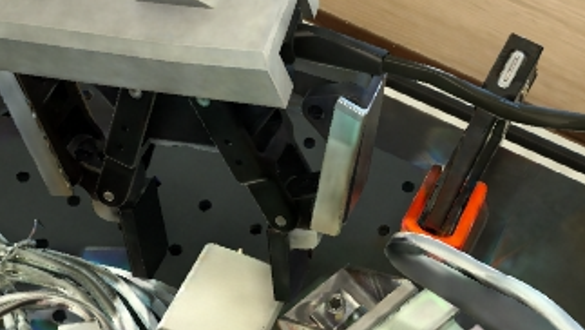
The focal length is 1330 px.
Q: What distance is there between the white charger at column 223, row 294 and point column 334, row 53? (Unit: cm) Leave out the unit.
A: 19.9
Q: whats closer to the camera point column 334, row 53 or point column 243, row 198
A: point column 334, row 53
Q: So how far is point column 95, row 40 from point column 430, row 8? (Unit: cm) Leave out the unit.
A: 43.2
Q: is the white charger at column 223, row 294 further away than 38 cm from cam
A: Yes.
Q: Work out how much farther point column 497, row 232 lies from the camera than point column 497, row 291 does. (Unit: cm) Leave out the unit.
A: 18.2
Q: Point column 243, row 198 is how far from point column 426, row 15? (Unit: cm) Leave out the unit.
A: 21.9
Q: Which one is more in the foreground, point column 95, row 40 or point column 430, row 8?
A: point column 95, row 40
